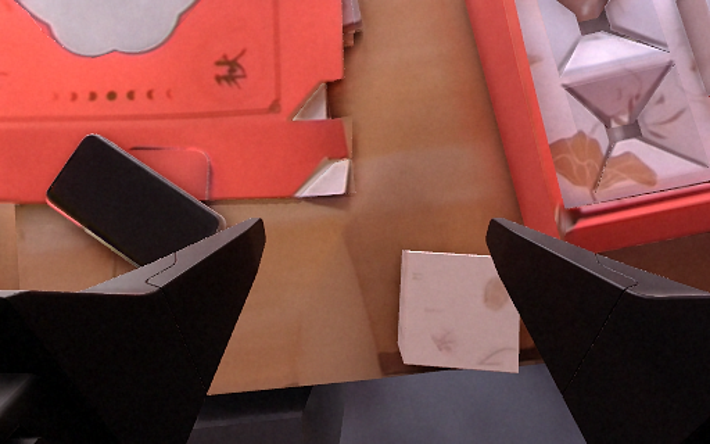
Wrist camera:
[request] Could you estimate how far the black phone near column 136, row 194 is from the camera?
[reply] roughly 25.9cm
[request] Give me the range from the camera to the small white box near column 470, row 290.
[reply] roughly 21.0cm
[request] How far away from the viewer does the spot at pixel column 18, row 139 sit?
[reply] roughly 26.6cm
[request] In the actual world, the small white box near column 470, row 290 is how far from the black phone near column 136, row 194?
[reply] roughly 30.0cm
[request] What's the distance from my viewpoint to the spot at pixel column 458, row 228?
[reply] roughly 25.8cm
